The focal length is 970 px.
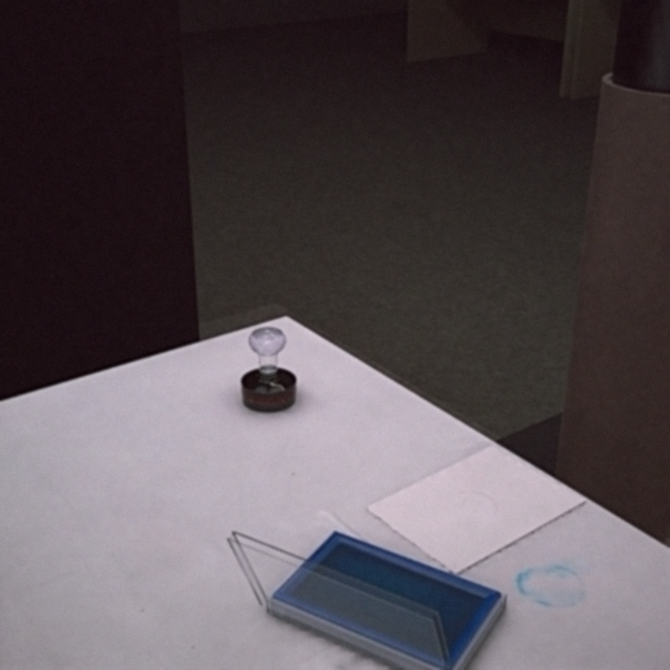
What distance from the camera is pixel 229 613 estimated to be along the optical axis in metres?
0.664

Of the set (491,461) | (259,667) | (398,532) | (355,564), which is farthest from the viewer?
(491,461)

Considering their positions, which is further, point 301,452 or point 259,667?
point 301,452

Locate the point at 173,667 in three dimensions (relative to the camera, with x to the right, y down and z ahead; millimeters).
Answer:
(-103, 212, 619)

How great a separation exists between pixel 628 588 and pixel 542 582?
2.37 inches

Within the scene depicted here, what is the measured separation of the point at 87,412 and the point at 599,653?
1.667ft

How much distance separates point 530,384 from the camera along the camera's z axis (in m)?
2.219

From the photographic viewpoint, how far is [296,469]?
2.701 ft

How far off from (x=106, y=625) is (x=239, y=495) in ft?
0.552

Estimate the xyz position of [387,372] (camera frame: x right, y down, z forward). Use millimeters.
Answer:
(123, 88, 2266)

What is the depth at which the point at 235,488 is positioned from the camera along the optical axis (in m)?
0.798

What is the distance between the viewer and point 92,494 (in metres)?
0.791

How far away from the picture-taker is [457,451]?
0.850 m

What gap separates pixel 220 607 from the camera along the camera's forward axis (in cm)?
67.0

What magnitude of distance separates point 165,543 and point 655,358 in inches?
25.67

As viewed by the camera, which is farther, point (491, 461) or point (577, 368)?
point (577, 368)

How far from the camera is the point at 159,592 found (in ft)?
2.241
